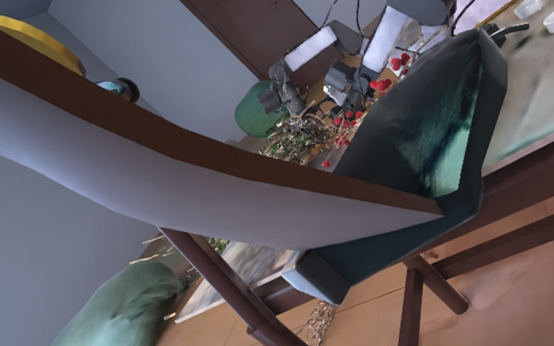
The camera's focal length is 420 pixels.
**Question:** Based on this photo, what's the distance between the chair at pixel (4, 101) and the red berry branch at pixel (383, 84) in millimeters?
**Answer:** Roughly 493 millimetres.

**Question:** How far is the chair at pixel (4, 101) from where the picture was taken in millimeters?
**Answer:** Roughly 134 millimetres.

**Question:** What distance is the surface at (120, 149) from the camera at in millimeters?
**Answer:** Roughly 146 millimetres.

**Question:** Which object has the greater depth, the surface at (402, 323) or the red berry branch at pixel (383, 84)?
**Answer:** The surface at (402, 323).

